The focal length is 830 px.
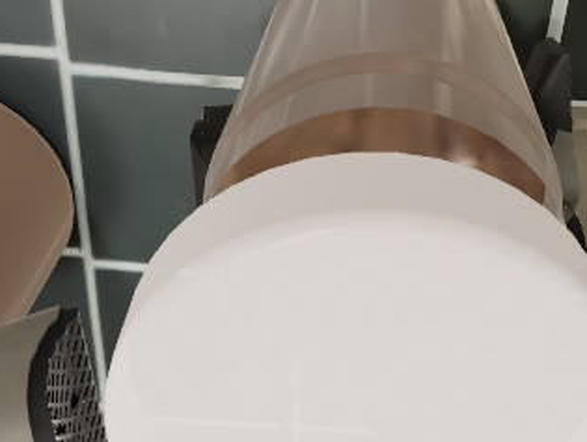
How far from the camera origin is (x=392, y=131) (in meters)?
0.209

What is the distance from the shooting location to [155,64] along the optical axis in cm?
34.5

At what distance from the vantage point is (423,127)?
208 mm

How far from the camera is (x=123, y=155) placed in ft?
1.215

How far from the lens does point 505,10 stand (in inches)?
12.45

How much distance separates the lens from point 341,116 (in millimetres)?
208

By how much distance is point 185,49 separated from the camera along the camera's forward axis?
340mm

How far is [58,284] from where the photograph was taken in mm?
413

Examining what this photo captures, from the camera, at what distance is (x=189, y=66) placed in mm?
344
